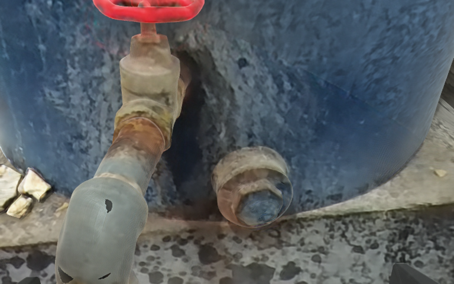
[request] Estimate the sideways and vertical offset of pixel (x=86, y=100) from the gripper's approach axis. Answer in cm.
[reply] To center pixel (x=86, y=100) on the tool axis, the gripper moves 9.8cm to the left and 4.2cm down.
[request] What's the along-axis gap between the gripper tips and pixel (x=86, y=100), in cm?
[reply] 24.0cm along the approach axis.
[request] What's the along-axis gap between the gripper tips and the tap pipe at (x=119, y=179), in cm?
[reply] 7.9cm along the approach axis.
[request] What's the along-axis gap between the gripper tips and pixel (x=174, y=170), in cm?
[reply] 23.0cm along the approach axis.
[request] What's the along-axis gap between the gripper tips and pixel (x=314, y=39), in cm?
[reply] 22.4cm along the approach axis.
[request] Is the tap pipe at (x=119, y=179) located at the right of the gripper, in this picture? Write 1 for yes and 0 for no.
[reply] 0
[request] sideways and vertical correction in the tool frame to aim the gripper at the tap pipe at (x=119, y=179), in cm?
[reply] It's 4.1cm to the left and 1.6cm down in the gripper's frame.
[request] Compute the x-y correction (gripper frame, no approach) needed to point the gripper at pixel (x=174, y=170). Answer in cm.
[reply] In the tool frame, pointing the fingers straight at pixel (x=174, y=170) calls for a shift of 3.2cm to the left and 10.2cm down.
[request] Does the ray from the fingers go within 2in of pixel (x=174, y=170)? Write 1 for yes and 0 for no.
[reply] 0
